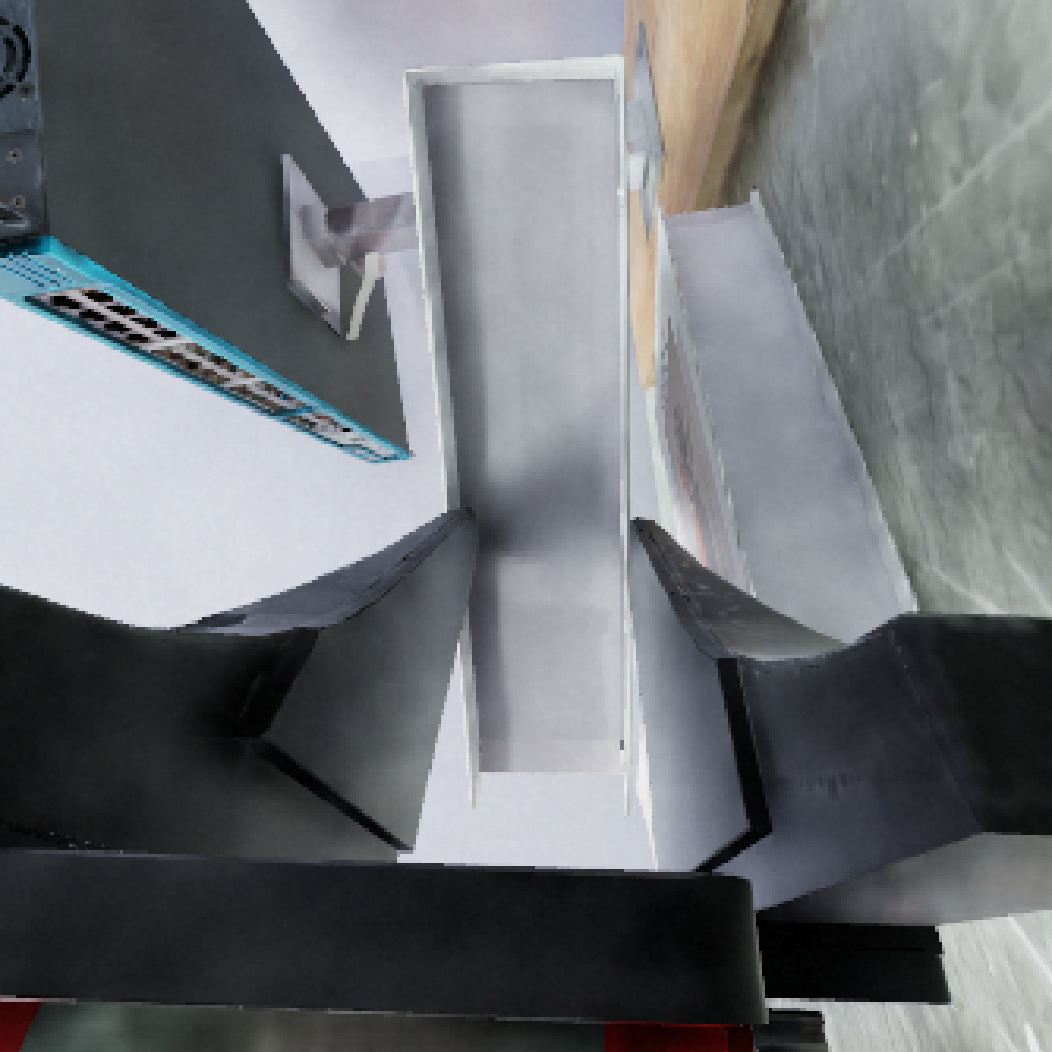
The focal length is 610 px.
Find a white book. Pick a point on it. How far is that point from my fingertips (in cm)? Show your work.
Where the fingertips would meet: at (550, 513), depth ≈ 14.0 cm
White book: at (549, 137), depth ≈ 12.0 cm
Ahead = object depth - fingertip depth = 12.0 - 14.0 = -2.0 cm
Right of the fingertips ≈ 0.0 cm
Down from the fingertips ≈ -7.4 cm
Straight-line distance = √(ahead² + right² + down²) = √((-2.0)² + 0.0² + (-7.4)²) = 7.7 cm
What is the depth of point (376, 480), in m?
0.72
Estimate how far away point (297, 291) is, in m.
0.42
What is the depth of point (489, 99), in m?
0.12
